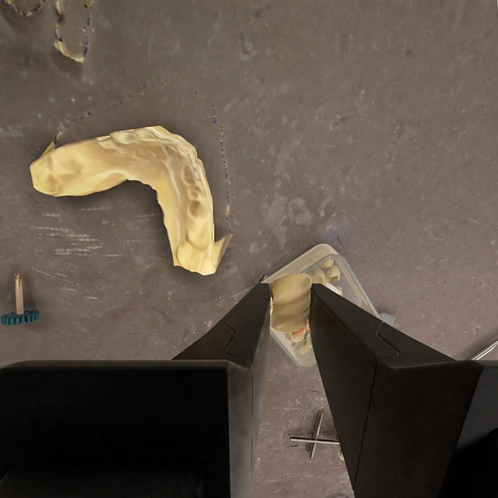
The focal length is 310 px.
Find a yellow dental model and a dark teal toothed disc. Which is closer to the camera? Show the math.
Yellow dental model: pixel (73, 161), depth ≈ 10.3 cm
Dark teal toothed disc: pixel (9, 320), depth ≈ 13.0 cm
Comparison: 10.3 < 13.0
Closer to the camera: yellow dental model
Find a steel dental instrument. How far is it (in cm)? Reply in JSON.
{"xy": [474, 357], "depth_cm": 19.6}
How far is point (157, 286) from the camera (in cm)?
15.0
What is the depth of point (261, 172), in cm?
13.7
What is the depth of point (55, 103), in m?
0.116
